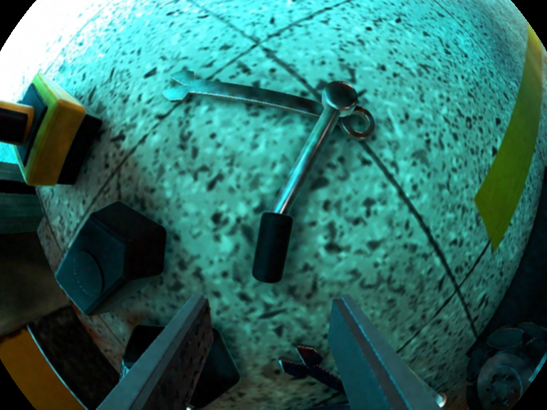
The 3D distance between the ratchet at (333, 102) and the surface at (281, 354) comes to 20.3 centimetres.
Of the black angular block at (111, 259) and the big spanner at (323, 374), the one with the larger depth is the big spanner.
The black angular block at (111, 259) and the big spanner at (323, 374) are 19.4 centimetres apart.
